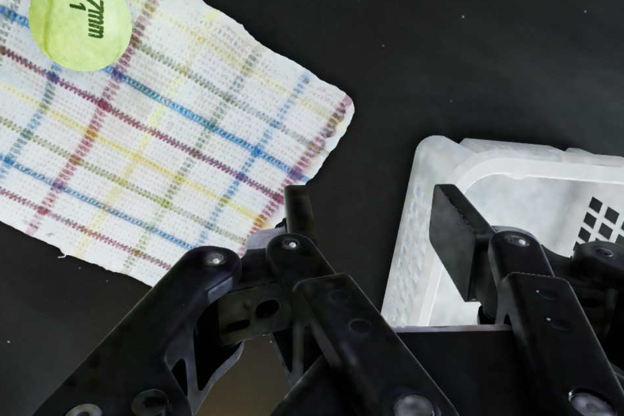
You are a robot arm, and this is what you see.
In the gripper's forward direction, the gap from the tips to the tennis ball at <83, 13> measures 18.5 cm.
Relative to my fingers, the tennis ball at <83, 13> is on my left.
Of pixel <523, 144> and pixel <509, 166>, the fingers are closer to pixel <509, 166>.
In the wrist camera frame, the gripper points at the tennis ball at <83, 13> by going up.
